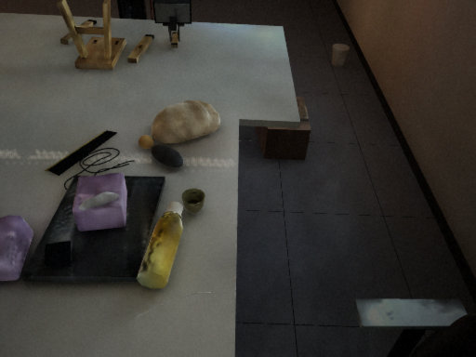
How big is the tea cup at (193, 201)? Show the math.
Real size: about 6.1 cm
Opposite edges: (193, 188), (193, 213)
Apparent size = 213 - 188 = 25 px
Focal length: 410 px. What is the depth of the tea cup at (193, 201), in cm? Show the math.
Depth = focal length * real size / apparent size = 410 * 6.1 / 25 = 100.0 cm
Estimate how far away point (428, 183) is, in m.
2.141
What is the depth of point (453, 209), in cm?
189.0
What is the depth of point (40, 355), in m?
0.704
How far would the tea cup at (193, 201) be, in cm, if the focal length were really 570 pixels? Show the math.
Depth = focal length * real size / apparent size = 570 * 6.1 / 25 = 139.1 cm
